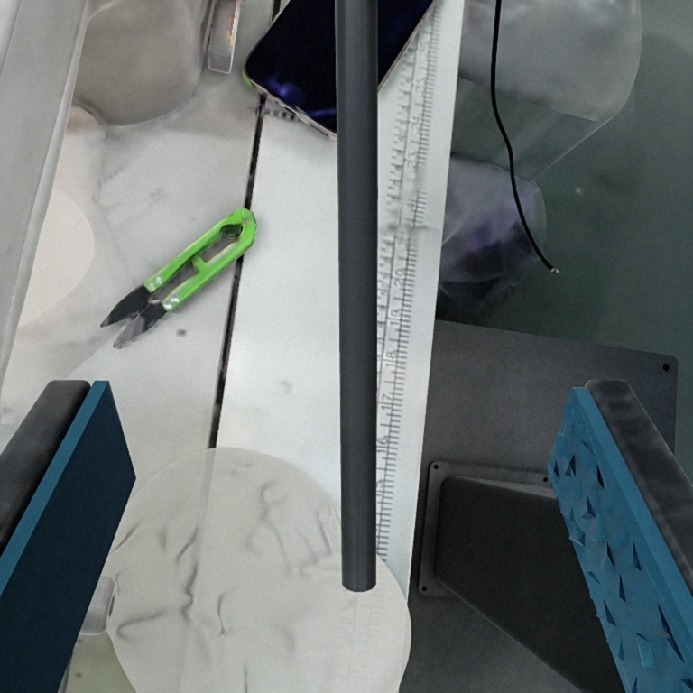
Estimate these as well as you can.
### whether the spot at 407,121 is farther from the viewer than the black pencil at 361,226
yes

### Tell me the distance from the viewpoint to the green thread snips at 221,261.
0.357 meters

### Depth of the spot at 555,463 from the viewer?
0.095 meters

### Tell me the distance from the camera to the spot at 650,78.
1.340 meters

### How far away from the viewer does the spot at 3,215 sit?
0.158 meters

